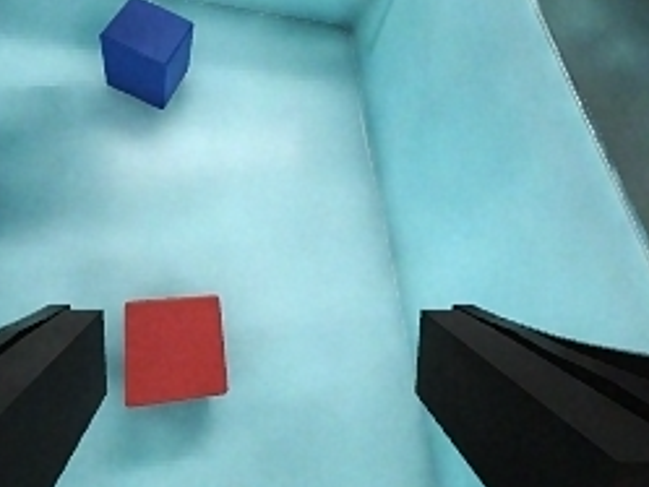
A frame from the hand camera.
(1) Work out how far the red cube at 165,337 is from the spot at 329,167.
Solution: Somewhere around 0.133 metres.
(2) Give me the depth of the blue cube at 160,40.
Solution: Estimated at 0.160 metres.
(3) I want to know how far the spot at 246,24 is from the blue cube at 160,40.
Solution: Somewhere around 0.086 metres.
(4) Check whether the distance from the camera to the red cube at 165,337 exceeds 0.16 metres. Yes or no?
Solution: no
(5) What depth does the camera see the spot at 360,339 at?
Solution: It's about 0.194 metres away.
